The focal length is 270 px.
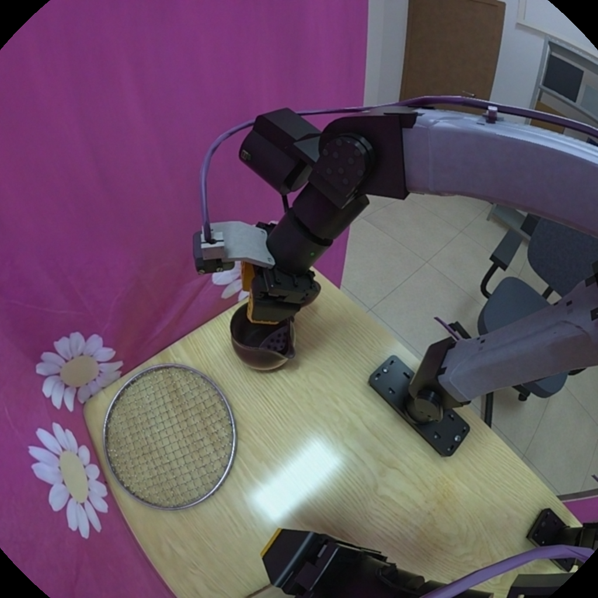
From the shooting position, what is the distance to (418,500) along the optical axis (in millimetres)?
307

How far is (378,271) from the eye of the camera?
62.90 inches

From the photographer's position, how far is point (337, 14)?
234mm

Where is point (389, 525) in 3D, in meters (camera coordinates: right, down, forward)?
(0.136, 0.342, 0.287)

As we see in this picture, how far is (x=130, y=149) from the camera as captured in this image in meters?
0.232

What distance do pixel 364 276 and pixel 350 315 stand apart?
1.102m

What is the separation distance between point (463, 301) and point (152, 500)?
1.731 meters

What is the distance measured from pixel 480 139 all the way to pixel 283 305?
242 millimetres

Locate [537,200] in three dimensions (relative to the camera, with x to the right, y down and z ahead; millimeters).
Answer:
(140, -58, 105)

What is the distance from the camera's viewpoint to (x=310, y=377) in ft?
1.470

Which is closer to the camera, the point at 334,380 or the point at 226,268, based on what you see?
the point at 226,268

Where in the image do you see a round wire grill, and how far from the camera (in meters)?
(139, 500), 0.292 meters

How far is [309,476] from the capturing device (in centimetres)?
34.6

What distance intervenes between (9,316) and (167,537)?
40.4 cm

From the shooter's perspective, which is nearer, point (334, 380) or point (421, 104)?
point (421, 104)

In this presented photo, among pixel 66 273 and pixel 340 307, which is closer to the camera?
pixel 66 273

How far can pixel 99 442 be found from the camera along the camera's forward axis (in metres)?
0.355

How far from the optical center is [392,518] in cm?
29.4
